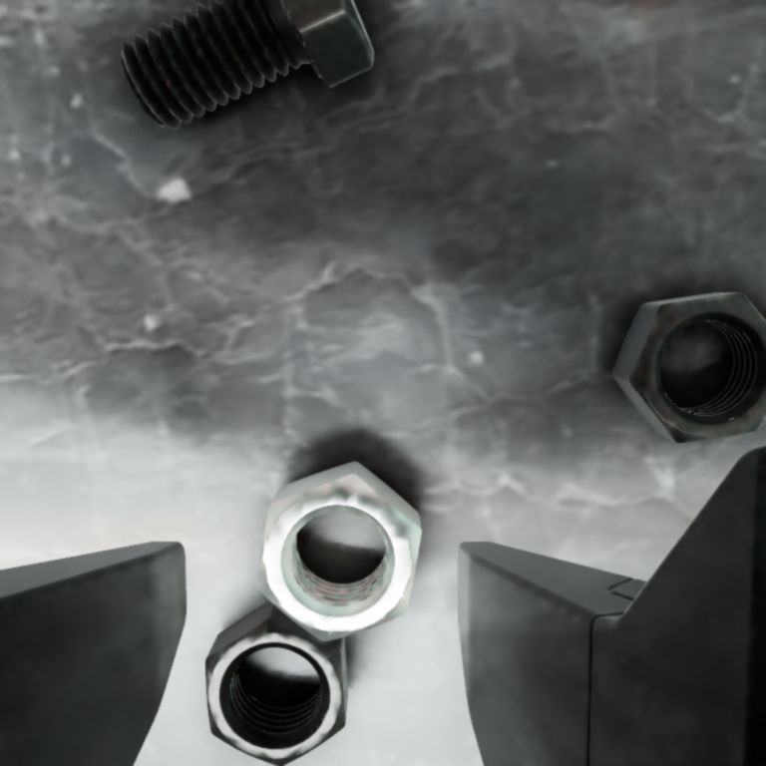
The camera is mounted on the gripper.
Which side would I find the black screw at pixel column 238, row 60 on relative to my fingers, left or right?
I'm going with left.
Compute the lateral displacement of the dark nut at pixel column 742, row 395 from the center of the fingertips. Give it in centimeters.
Estimate: 6.2 cm to the right.
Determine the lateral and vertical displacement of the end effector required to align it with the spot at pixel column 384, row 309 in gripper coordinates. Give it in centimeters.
Shift 0.8 cm to the right and 3.5 cm up.
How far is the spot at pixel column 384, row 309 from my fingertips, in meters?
My estimate: 0.046 m.
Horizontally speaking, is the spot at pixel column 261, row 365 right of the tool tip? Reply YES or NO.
NO
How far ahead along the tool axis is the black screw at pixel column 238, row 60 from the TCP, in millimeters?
Close to 15 mm.
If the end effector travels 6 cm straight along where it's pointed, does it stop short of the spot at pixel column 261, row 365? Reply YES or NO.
NO
